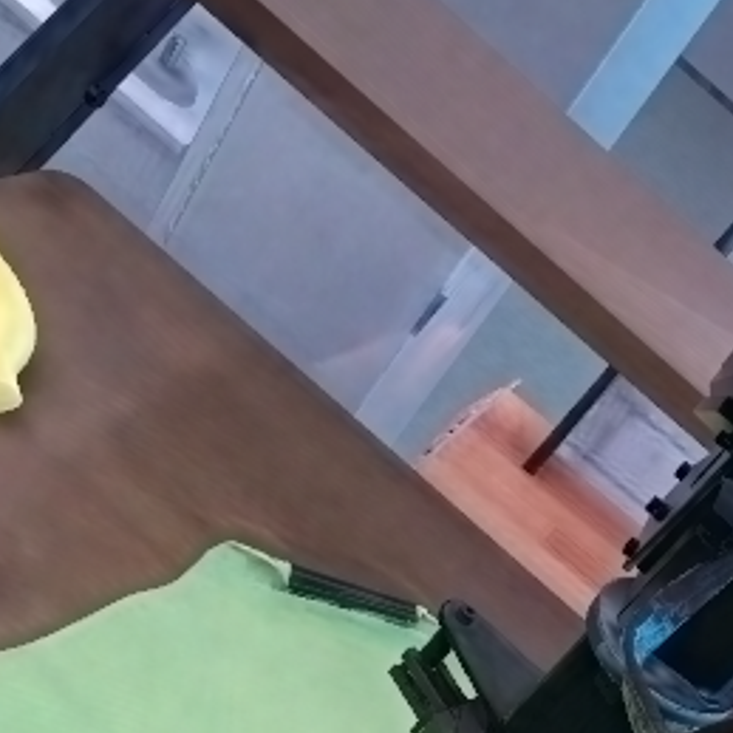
Q1. Between the spot at [414, 641] and the spot at [366, 434], what's closest to the camera? Answer in a sentence.
A1. For the spot at [414, 641] versus the spot at [366, 434], closer to the camera is the spot at [414, 641].

Q2. Compute the depth of the spot at [618, 601] in camera coordinates. [cm] Tell me briefly.
A2. The spot at [618, 601] appears at a camera distance of 28.2cm.

Q3. The spot at [270, 442] nearer to the lens than the spot at [80, 496]? (Y/N)
A3. N

Q4. The spot at [343, 573] from the spot at [270, 442], distance, in cm? Answer in a sentence.
A4. The estimated distance from the spot at [270, 442] to the spot at [343, 573] is 6.3cm.

Q5. Check: the spot at [343, 573] nearer than 90cm to camera? (Y/N)
A5. Y

